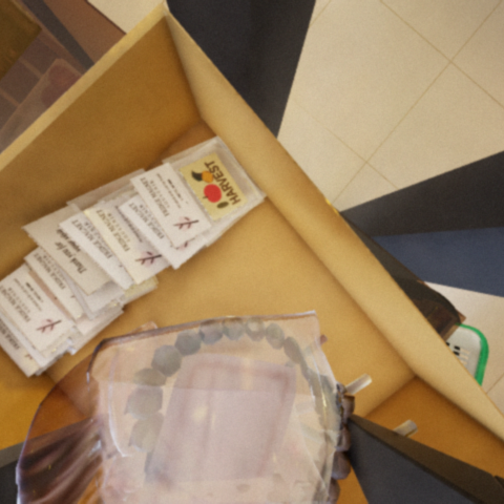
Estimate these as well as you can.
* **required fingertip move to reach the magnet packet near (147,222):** Left: 6.6 centimetres, up: 8.4 centimetres and forward: 7.6 centimetres
